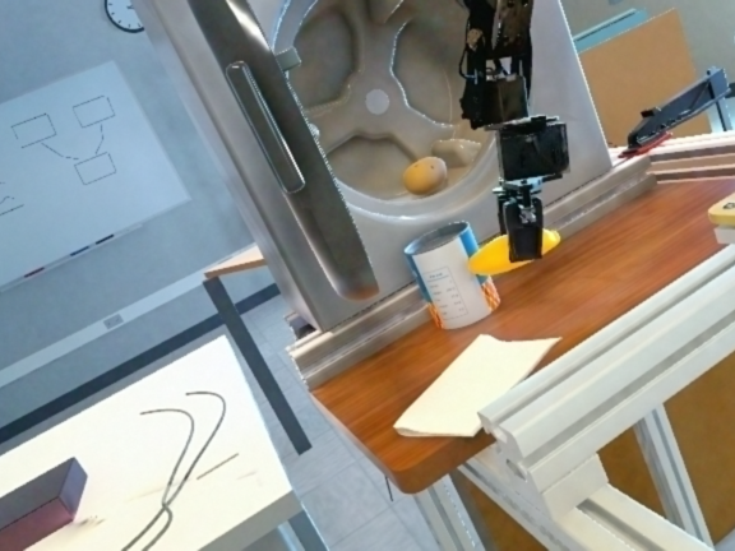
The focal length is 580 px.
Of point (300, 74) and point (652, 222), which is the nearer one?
point (652, 222)

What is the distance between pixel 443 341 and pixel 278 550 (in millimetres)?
259

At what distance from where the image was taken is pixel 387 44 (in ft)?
2.177

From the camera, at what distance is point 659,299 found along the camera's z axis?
34.0 cm

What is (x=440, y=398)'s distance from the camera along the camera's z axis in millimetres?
415

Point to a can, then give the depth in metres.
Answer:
[457,242], 0.511 metres

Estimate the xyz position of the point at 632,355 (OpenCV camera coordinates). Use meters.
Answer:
(0.139, 0.042, 0.302)

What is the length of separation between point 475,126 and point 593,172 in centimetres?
22.9

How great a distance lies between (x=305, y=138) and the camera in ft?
0.901

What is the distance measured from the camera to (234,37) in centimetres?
26.9

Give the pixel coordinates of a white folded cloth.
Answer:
[470,375]

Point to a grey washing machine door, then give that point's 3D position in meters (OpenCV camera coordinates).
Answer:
(241,72), at (-0.053, -0.086, 0.249)

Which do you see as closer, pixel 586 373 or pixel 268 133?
pixel 268 133

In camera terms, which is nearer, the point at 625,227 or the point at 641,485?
the point at 625,227

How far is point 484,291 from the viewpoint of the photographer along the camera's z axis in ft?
1.724

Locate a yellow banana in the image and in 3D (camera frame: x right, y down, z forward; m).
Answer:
[488, 255], at (0.100, -0.016, 0.478)

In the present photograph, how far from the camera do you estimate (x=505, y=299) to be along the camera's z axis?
54.6 cm

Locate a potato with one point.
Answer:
[423, 181]

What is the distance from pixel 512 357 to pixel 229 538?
29.7 cm

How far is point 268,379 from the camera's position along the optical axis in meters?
1.990

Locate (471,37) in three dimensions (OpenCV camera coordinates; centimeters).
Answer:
(7.9, -17.9, 43.7)

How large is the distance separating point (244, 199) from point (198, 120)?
0.313 feet
